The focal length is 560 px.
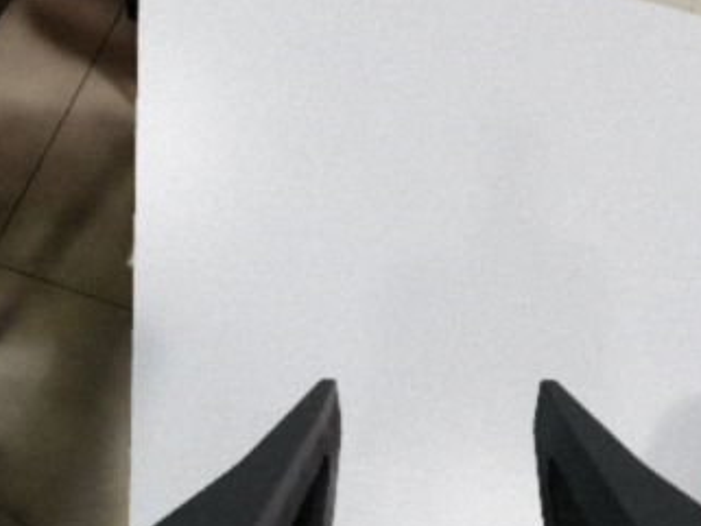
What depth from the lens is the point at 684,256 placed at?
298 mm

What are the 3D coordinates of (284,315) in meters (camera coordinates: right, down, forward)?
(-0.026, 0.023, 0.233)

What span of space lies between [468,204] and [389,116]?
0.182 feet

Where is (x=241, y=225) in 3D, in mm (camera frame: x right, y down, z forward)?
(-43, -14, 239)

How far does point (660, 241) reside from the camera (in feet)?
0.972

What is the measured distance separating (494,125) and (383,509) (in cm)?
19.5

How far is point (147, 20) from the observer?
0.256m

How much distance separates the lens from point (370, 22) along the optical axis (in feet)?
0.936

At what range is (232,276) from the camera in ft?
0.762

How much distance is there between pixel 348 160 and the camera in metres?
0.261

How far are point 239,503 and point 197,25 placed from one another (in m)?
0.239

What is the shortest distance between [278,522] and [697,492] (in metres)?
0.279

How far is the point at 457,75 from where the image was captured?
291mm

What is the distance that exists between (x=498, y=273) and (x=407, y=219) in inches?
2.04

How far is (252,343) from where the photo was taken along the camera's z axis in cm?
22.6

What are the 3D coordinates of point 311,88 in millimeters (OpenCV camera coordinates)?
(-15, -77, 267)

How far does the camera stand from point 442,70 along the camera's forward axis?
289 mm
